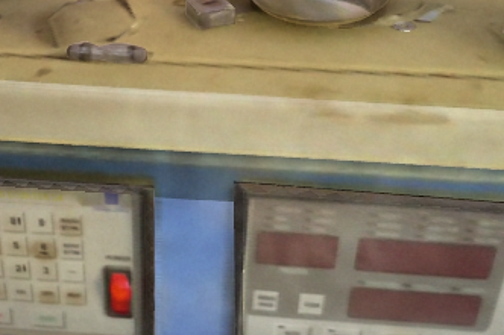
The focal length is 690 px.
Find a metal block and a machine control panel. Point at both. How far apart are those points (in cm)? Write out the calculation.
Metal block: at (220, 9), depth ≈ 32.7 cm
Machine control panel: at (495, 320), depth ≈ 33.5 cm
Offset across the image ≈ 20.1 cm
Depth offset = 33.5 − 32.7 = 0.8 cm
Distance = √(offset across the image² + depth offset²) = √(20.1² + 0.8²) = 20.1 cm
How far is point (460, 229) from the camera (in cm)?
31.5
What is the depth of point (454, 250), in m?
0.32
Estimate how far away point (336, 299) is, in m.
0.34
